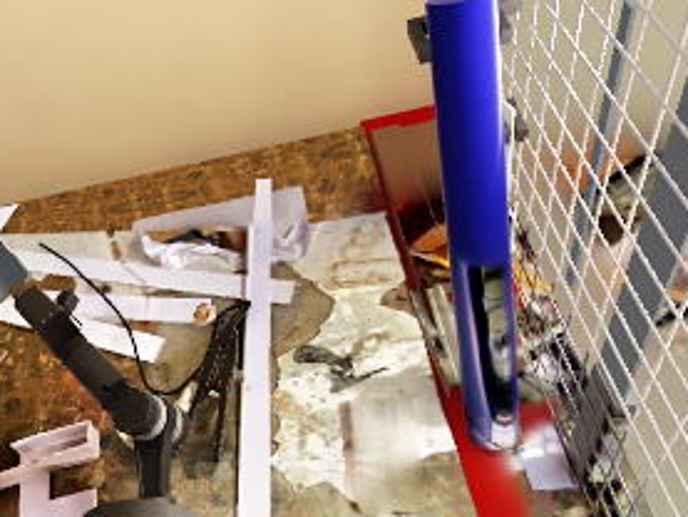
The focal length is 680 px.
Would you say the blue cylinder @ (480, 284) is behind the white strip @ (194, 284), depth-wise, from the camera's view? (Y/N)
N
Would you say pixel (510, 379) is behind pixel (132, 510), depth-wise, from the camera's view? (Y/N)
Y
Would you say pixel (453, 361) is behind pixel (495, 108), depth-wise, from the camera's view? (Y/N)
Y
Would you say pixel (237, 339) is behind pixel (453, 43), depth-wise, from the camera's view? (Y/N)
Y
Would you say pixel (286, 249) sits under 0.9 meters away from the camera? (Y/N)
N
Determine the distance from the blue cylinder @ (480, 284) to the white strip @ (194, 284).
0.52 meters
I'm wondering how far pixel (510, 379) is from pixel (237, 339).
0.40 meters
